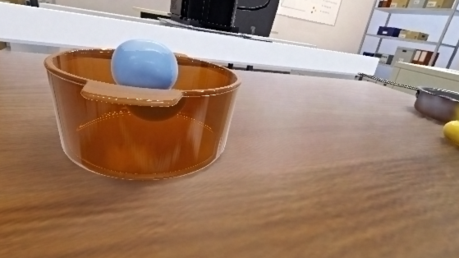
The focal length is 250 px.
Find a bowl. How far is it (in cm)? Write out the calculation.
Pixel: (182, 127)
Edges: (54, 109), (230, 121)
Apparent span = √((230 - 54)² + (121 - 109)²) = 176 px
Actual span ≈ 6.9 cm
Depth = focal length · actual span / apparent span = 250 · 6.9 / 176 = 9.8 cm
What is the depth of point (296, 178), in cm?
12.0
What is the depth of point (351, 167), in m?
0.140
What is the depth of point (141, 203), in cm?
8.9
